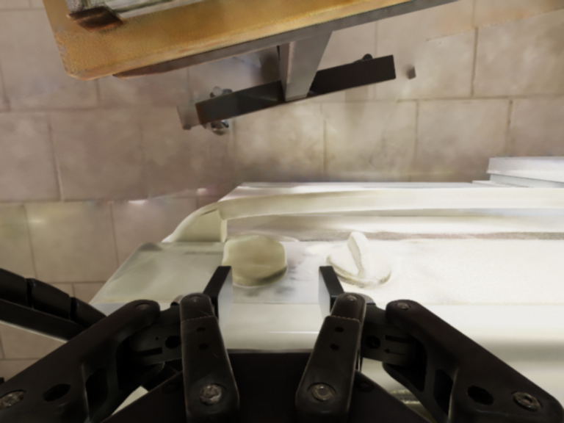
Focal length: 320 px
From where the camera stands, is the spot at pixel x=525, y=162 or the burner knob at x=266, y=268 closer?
the burner knob at x=266, y=268

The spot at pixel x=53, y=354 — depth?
~3.6 inches

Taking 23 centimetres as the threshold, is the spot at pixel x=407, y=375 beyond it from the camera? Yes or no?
no

